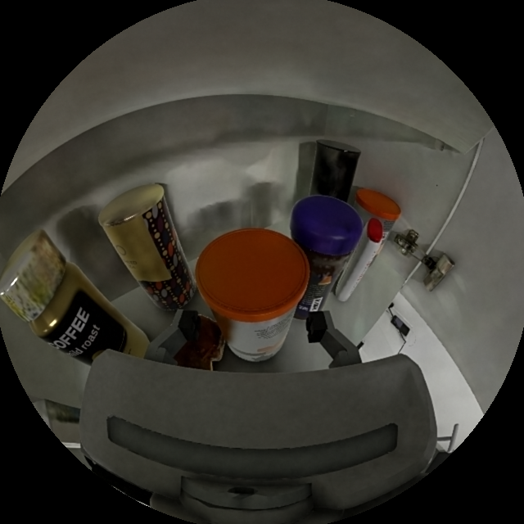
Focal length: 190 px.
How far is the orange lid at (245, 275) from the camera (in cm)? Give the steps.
Real size ≈ 7.3 cm
Endpoints: (194, 275), (309, 275)
Size in the image = 309 − 194 = 115 px
Distance = focal length × real size ÷ size in the image = 190 × 7.3 ÷ 115 = 12.1 cm
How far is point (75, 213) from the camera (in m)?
0.134
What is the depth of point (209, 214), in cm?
26.6
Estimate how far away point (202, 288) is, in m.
0.106
